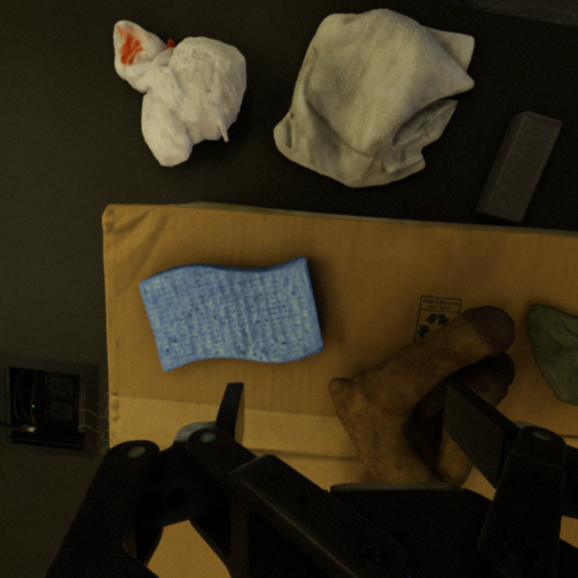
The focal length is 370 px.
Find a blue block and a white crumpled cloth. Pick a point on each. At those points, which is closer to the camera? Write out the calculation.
Blue block: pixel (241, 322), depth ~ 23.7 cm
White crumpled cloth: pixel (378, 140), depth ~ 43.8 cm
Depths: 23.7 < 43.8
Closer to the camera: blue block
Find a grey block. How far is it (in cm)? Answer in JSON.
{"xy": [526, 162], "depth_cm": 45.8}
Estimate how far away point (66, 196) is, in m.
0.492
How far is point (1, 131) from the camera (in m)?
0.473
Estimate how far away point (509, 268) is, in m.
0.252
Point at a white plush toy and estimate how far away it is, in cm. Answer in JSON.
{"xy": [202, 78], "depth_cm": 39.6}
